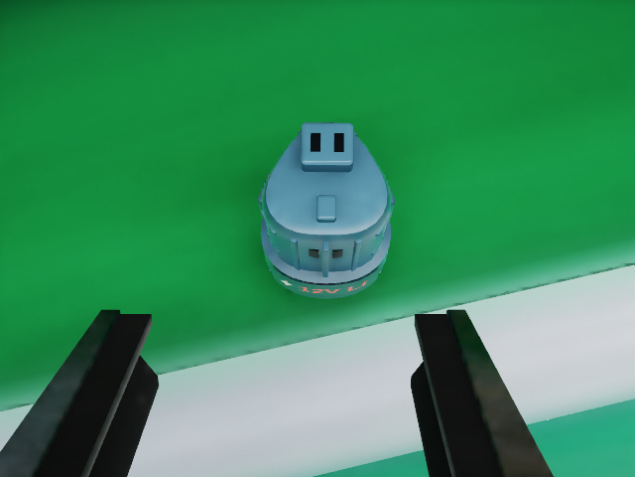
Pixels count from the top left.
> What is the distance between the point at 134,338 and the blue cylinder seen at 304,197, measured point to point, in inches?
~2.6in
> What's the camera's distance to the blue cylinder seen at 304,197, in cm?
~20.0cm
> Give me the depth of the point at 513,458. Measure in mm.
~119mm
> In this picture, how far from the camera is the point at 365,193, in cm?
~20.0cm
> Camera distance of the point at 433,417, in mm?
~152mm
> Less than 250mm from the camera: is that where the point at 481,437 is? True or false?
True
